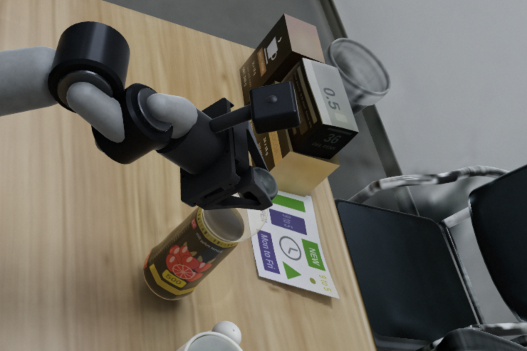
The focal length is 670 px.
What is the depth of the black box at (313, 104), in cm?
105.4
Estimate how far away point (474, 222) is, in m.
1.857
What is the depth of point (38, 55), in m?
0.565
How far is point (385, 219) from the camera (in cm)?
188.9
